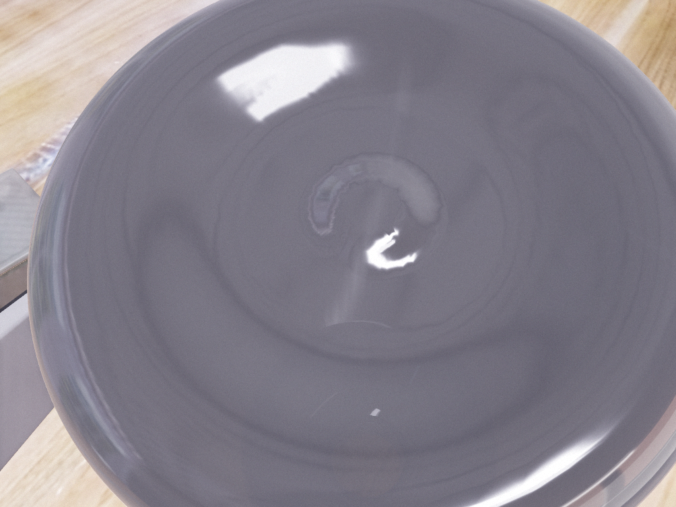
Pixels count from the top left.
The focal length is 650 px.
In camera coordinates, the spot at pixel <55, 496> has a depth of 29.4 cm.
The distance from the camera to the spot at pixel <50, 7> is 50.1 cm.
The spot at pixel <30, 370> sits 6.4 cm from the camera.
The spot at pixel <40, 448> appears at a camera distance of 30.7 cm.
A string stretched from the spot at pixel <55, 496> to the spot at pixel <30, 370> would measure 27.0 cm.
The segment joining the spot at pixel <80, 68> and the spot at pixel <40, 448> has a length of 27.8 cm.
